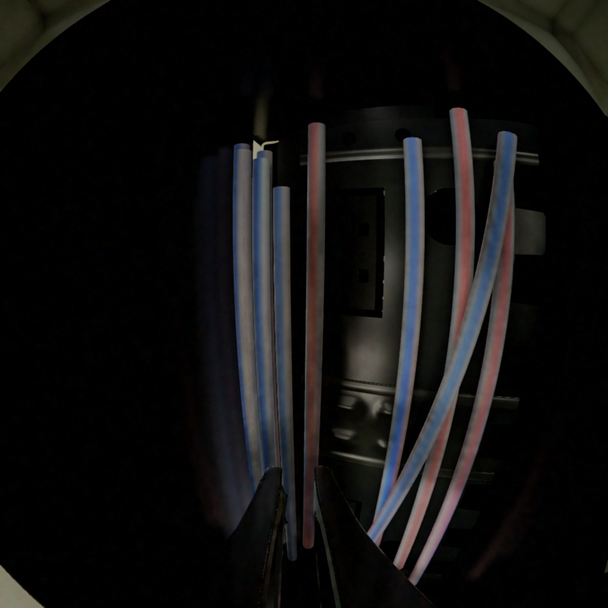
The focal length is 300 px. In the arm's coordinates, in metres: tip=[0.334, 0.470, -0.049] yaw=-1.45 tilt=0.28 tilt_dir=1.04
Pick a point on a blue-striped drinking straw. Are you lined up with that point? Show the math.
Blue-striped drinking straw: pixel (259, 216)
Where the gripper would land: (310, 442)
Offset right in the picture ≈ -0.016 m
Offset up in the picture ≈ 0.083 m
Picture right, in the arm's axes = (cos(yaw), sin(yaw)) = (cos(-1.45), sin(-1.45)) = (0.121, -0.993)
Picture up, in the arm's axes = (-sin(yaw), cos(yaw)) = (0.993, 0.121)
Move = offset right * picture right + offset up * picture up = -0.016 * (0.121, -0.993) + 0.083 * (0.993, 0.121) = (0.080, 0.026) m
Target = tip + move = (0.334, 0.470) + (0.080, 0.026) = (0.414, 0.496) m
Distance to move = sqrt(0.080^2 + 0.026^2) = 0.084 m
Lined up (within 0.02 m)? 0.084 >= 0.02, so no
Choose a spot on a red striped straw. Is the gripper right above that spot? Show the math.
Red striped straw: pixel (314, 274)
Where the gripper would land: (310, 442)
Offset right in the picture ≈ 0.002 m
Offset up in the picture ≈ 0.064 m
Picture right, in the arm's axes = (cos(yaw), sin(yaw)) = (cos(-1.45), sin(-1.45)) = (0.121, -0.993)
Picture up, in the arm's axes = (-sin(yaw), cos(yaw)) = (0.993, 0.121)
Move = offset right * picture right + offset up * picture up = 0.002 * (0.121, -0.993) + 0.064 * (0.993, 0.121) = (0.064, 0.006) m
Target = tip + move = (0.334, 0.470) + (0.064, 0.006) = (0.398, 0.476) m
Distance to move = sqrt(0.064^2 + 0.006^2) = 0.064 m
Lined up (within 0.02 m)? 0.064 >= 0.02, so no
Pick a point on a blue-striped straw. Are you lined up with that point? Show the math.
Blue-striped straw: pixel (244, 331)
Where the gripper would land: (310, 442)
Offset right in the picture ≈ -0.021 m
Offset up in the picture ≈ 0.046 m
Picture right, in the arm's axes = (cos(yaw), sin(yaw)) = (cos(-1.45), sin(-1.45)) = (0.121, -0.993)
Picture up, in the arm's axes = (-sin(yaw), cos(yaw)) = (0.993, 0.121)
Move = offset right * picture right + offset up * picture up = -0.021 * (0.121, -0.993) + 0.046 * (0.993, 0.121) = (0.043, 0.026) m
Target = tip + move = (0.334, 0.470) + (0.043, 0.026) = (0.377, 0.496) m
Distance to move = sqrt(0.043^2 + 0.026^2) = 0.050 m
Lined up (within 0.02 m)? 0.050 >= 0.02, so no
